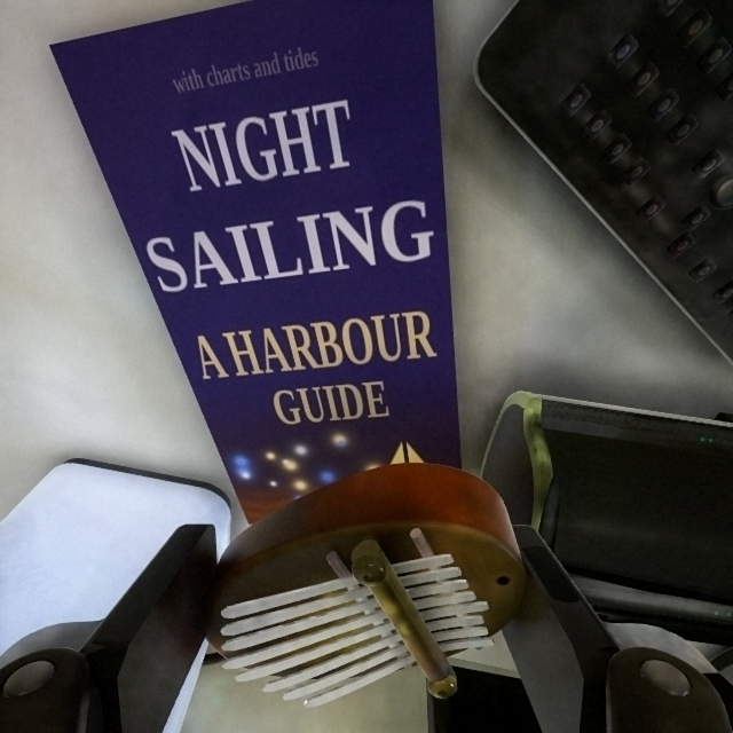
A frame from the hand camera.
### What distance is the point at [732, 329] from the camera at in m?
0.152

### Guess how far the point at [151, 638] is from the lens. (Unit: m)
0.070

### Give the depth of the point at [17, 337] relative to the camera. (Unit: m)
0.202

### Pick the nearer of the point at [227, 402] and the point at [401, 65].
point at [401, 65]

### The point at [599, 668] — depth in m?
0.061

